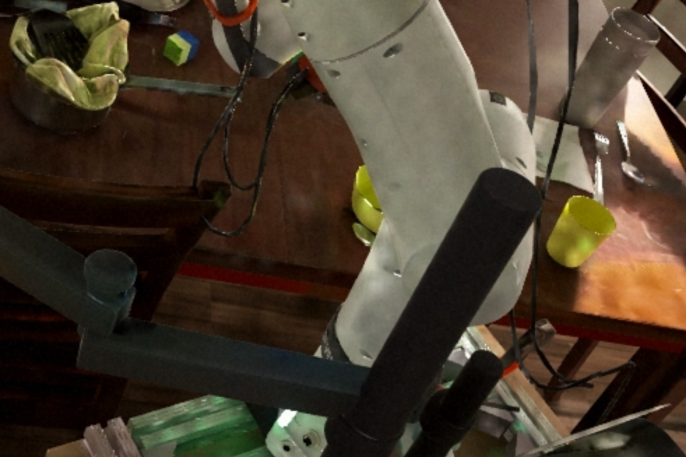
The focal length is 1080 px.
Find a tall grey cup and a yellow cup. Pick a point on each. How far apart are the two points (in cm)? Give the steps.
Tall grey cup: pixel (583, 112), depth ≈ 182.9 cm
Yellow cup: pixel (580, 242), depth ≈ 151.9 cm
Difference across the image ≈ 22.5 cm
Depth difference = 182.9 - 151.9 = 31.0 cm
Distance = √(difference across the image² + depth difference²) = √(22.5² + 31.0²) = 38.3 cm
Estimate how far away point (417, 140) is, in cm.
83.0
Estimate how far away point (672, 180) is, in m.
1.83
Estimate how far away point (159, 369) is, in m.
0.60
